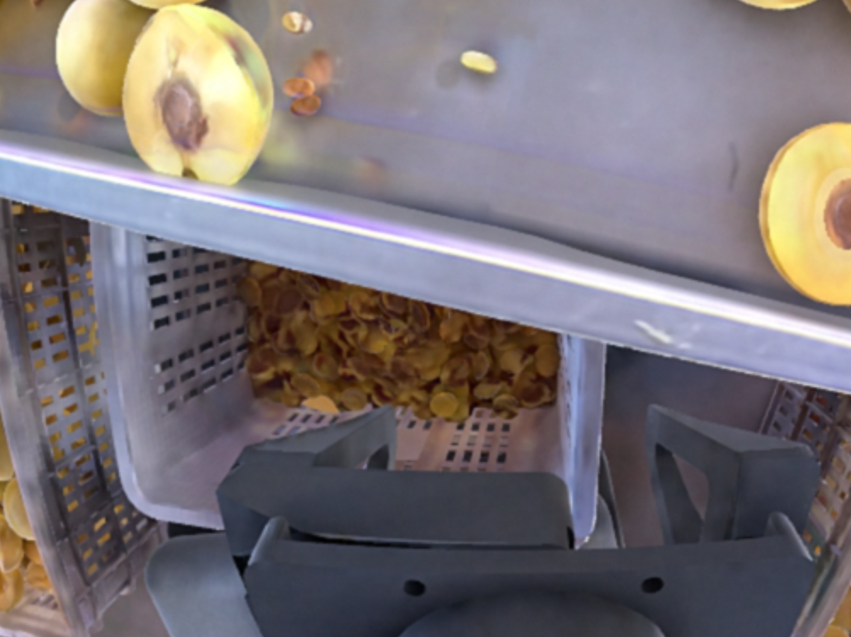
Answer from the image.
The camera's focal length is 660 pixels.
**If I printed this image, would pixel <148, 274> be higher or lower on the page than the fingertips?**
higher

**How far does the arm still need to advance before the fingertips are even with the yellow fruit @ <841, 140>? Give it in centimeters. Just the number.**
5.1

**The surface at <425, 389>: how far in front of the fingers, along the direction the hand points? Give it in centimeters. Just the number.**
39.1

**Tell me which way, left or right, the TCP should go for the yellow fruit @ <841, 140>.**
right

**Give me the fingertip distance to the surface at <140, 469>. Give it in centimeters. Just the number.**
37.8

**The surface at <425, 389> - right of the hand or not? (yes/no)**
no

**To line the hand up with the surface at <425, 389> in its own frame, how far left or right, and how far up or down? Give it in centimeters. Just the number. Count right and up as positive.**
[-8.6, -19.8]

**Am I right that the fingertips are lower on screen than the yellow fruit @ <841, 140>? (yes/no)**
yes

